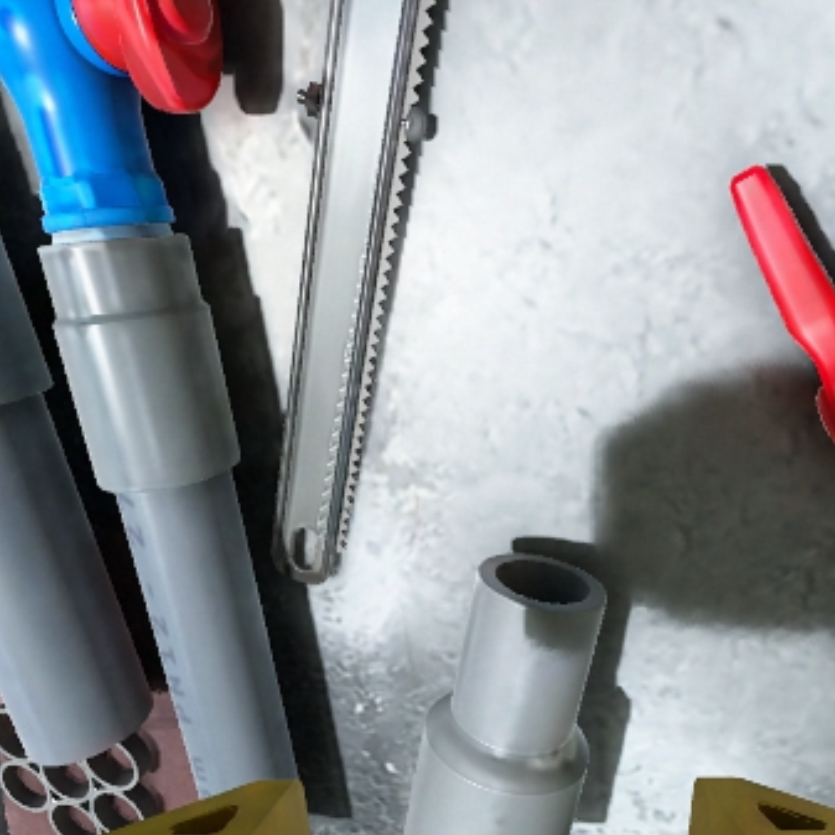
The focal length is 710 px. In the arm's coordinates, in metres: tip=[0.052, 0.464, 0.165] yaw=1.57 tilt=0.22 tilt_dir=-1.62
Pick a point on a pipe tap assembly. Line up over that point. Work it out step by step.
Pipe tap assembly: pixel (144, 6)
Spot straight below the gripper: (582, 514)
Offset right in the image ≈ -0.078 m
Offset up in the image ≈ 0.105 m
Image right, in the arm's axes = (cos(yaw), sin(yaw)) = (cos(1.57), sin(1.57)) = (0.001, 1.000)
Image up, in the arm's axes = (-sin(yaw), cos(yaw)) = (-1.000, 0.001)
Move = offset right × image right + offset up × image up = -0.078 × (0.001, 1.000) + 0.105 × (-1.000, 0.001) = (-0.105, -0.078) m
Target = tip + move = (0.052, 0.464) + (-0.105, -0.078) = (-0.053, 0.386) m
Length of the move = √((-0.105)² + (-0.078)²) = 0.131 m
Already lined up (within 0.02 m)? 0.131 ≥ 0.02, so no
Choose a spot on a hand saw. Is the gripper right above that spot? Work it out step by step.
Hand saw: pixel (355, 204)
Spot straight below the gripper: (582, 514)
Offset right in the image ≈ -0.051 m
Offset up in the image ≈ 0.072 m
Image right, in the arm's axes = (cos(yaw), sin(yaw)) = (cos(1.57), sin(1.57)) = (0.001, 1.000)
Image up, in the arm's axes = (-sin(yaw), cos(yaw)) = (-1.000, 0.001)
Move = offset right × image right + offset up × image up = -0.051 × (0.001, 1.000) + 0.072 × (-1.000, 0.001) = (-0.072, -0.051) m
Target = tip + move = (0.052, 0.464) + (-0.072, -0.051) = (-0.020, 0.413) m
Length of the move = √((-0.072)² + (-0.051)²) = 0.088 m
Lined up (within 0.02 m)? 0.088 ≥ 0.02, so no
